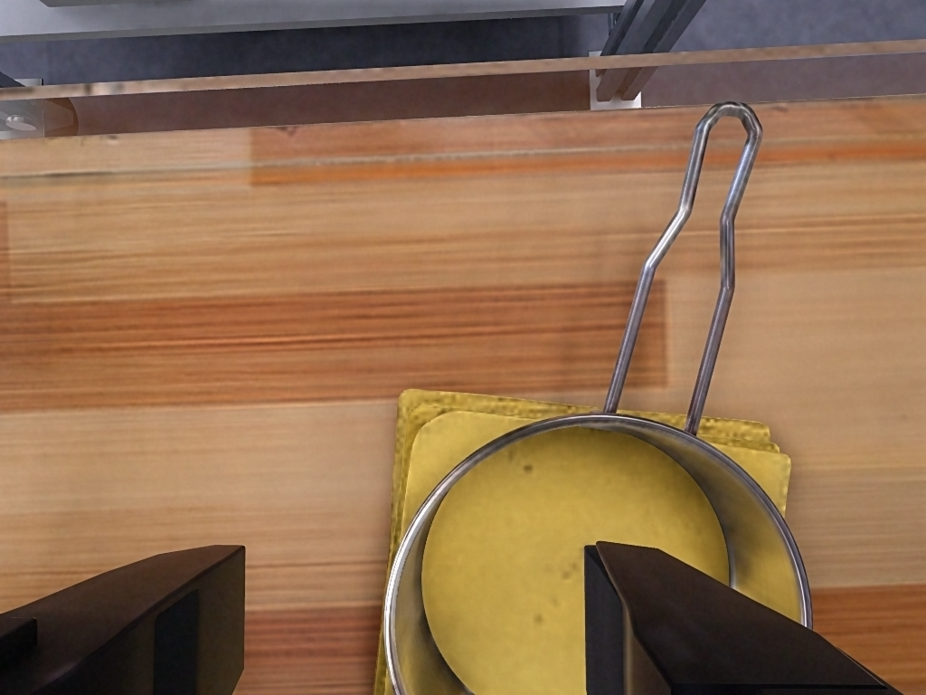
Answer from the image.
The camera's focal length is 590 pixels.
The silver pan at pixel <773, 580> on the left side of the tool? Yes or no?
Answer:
no
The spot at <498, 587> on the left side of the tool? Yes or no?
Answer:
no
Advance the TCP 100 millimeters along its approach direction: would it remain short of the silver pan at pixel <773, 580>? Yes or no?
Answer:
no
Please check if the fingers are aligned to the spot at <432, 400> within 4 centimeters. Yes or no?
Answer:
yes
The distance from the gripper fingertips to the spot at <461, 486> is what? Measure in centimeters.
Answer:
7.5 centimeters
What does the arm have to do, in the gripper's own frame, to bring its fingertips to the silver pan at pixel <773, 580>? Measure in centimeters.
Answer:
right: 8.5 centimeters, down: 1.8 centimeters, forward: 5.7 centimeters
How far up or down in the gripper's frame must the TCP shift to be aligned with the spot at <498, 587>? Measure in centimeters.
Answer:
down: 2.7 centimeters
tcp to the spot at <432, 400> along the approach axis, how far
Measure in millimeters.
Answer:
79 millimeters
